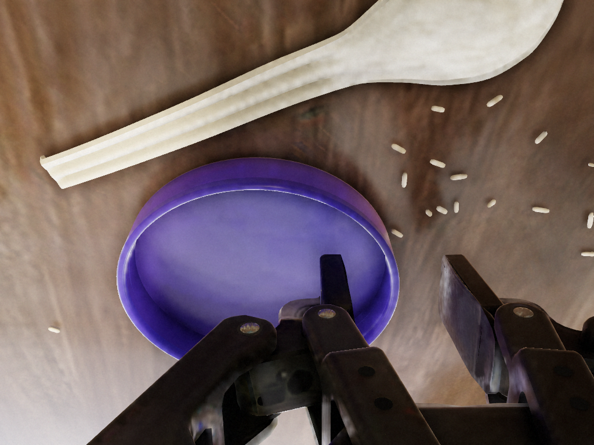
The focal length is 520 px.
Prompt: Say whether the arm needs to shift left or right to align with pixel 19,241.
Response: left

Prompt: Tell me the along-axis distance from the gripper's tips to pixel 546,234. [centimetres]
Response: 1.3

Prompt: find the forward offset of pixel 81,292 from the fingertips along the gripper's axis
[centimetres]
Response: 2.1

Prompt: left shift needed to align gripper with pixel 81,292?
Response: Yes

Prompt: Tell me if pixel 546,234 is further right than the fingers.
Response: Yes

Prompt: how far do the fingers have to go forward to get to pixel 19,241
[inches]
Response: 0.4

